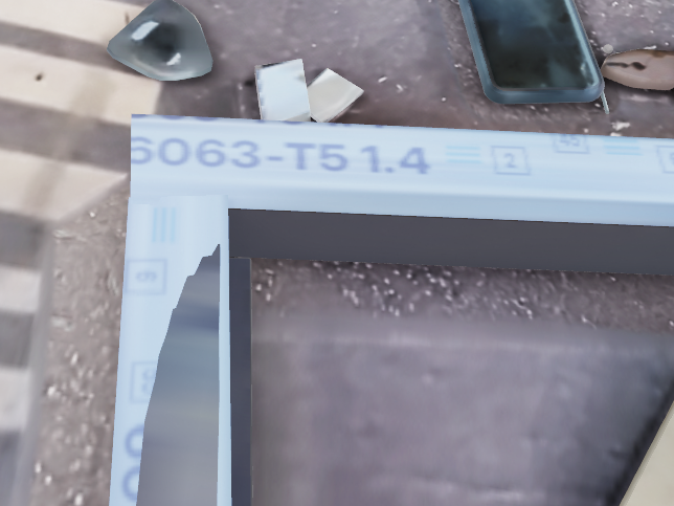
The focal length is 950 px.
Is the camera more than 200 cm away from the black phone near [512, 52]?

no

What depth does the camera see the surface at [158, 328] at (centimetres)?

45.5

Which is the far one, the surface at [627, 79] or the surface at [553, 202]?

surface at [627, 79]

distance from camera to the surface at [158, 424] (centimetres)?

42.8

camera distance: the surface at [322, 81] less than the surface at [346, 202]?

no

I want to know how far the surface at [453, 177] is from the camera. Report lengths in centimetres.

53.3

